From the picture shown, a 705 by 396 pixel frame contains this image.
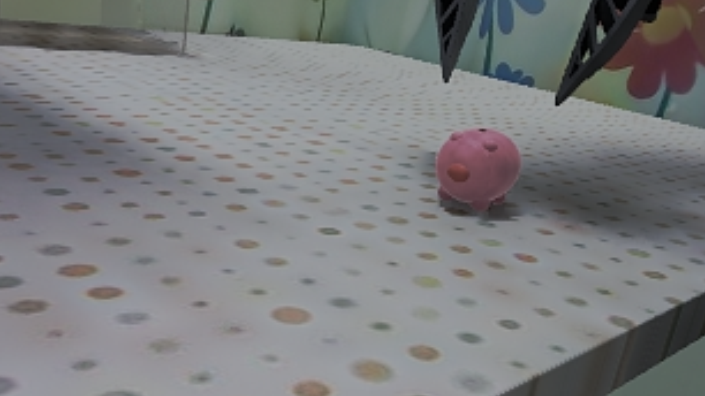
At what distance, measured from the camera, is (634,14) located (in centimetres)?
30.6

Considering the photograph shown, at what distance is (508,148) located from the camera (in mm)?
298

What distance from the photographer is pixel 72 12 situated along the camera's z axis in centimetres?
70.7

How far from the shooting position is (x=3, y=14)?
0.66m

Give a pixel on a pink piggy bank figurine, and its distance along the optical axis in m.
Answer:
[484, 166], 0.289 m

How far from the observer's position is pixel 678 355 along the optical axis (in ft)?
2.58

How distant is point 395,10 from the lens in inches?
38.78

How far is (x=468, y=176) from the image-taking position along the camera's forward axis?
0.29 metres
